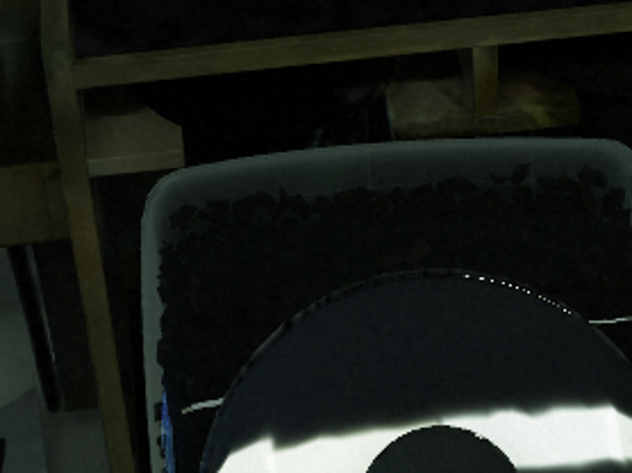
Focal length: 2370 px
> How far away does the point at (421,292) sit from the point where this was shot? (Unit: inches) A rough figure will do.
About 25 inches from the camera.
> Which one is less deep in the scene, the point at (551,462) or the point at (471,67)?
Looks like the point at (551,462).
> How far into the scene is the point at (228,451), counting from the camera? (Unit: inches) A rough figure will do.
Its depth is about 24 inches.
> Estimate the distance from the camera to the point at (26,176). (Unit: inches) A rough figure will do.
Somewhere near 31 inches.
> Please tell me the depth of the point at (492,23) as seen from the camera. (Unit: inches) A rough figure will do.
Around 29 inches.
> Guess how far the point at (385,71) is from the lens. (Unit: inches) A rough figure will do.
Around 31 inches.
